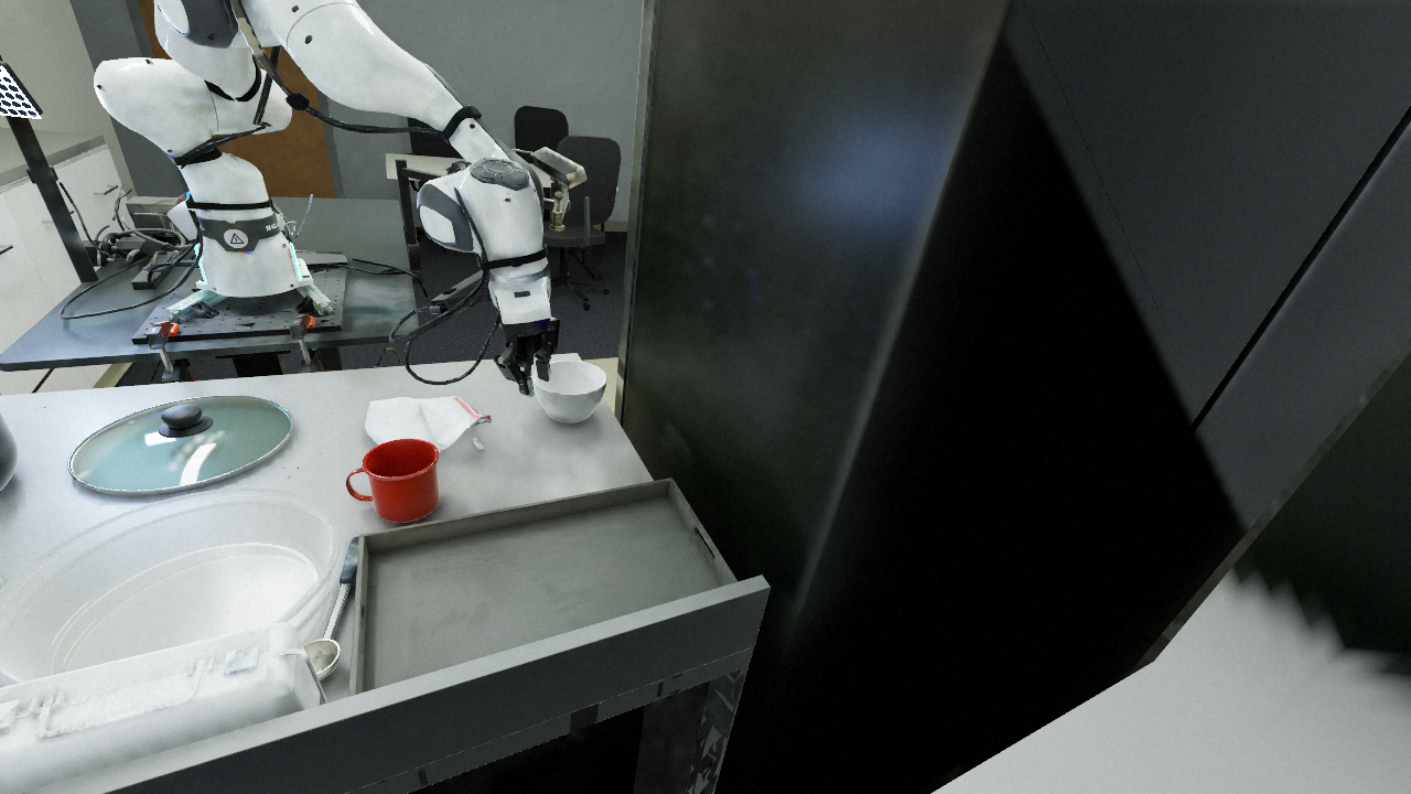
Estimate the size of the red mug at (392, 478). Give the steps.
Real size: about 11.0 cm
Opposite edges: (392, 440), (392, 521)
Apparent size = 521 - 440 = 81 px
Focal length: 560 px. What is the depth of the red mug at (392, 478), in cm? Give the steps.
Distance from the camera = focal length * real size / apparent size = 560 * 11.0 / 81 = 76.0 cm
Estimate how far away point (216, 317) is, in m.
1.062
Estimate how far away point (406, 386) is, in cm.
104.0
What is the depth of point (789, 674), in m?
0.750
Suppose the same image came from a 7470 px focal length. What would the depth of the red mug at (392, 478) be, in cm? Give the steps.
Distance from the camera = focal length * real size / apparent size = 7470 * 11.0 / 81 = 1014.4 cm
